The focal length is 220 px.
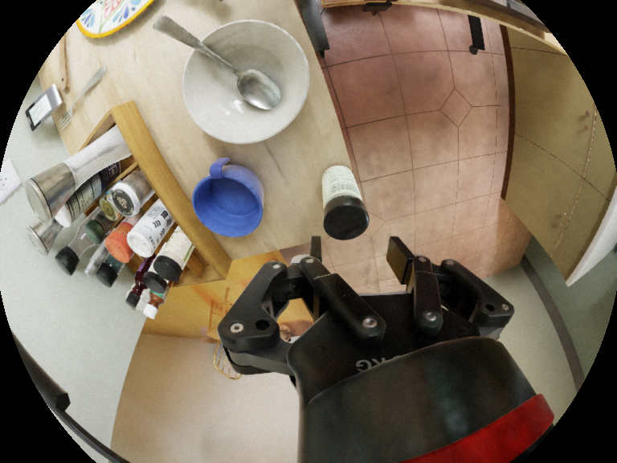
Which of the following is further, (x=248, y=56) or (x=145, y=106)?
(x=145, y=106)

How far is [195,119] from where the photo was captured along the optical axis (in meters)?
0.203

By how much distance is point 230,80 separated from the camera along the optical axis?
21.2 centimetres

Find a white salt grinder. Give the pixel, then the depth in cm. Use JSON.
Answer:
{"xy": [93, 163], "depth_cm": 17.9}

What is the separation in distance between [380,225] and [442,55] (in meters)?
1.240

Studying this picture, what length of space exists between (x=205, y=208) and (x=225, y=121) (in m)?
0.146

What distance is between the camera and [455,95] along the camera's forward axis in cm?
89.1

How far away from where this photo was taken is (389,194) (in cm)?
136.8

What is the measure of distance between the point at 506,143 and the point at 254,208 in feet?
5.850

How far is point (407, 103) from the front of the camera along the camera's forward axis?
973mm

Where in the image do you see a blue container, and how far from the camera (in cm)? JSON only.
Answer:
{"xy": [243, 195], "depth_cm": 32.9}

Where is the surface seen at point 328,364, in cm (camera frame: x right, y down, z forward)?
(0.7, 4.3, 6.1)

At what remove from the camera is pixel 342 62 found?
858 millimetres

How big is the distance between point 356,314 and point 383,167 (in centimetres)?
132.2

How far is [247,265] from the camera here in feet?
6.075

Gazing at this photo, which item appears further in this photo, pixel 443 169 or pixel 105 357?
pixel 443 169

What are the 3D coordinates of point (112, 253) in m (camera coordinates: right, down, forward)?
(-0.328, 0.037, 0.255)

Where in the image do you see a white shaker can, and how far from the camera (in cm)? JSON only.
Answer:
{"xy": [156, 224], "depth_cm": 26.4}

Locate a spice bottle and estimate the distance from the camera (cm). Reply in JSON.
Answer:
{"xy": [177, 243], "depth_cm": 30.8}

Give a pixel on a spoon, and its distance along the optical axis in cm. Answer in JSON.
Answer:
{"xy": [251, 79], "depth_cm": 20.3}

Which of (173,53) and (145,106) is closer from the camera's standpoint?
(173,53)

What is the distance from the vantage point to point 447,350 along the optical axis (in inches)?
1.40
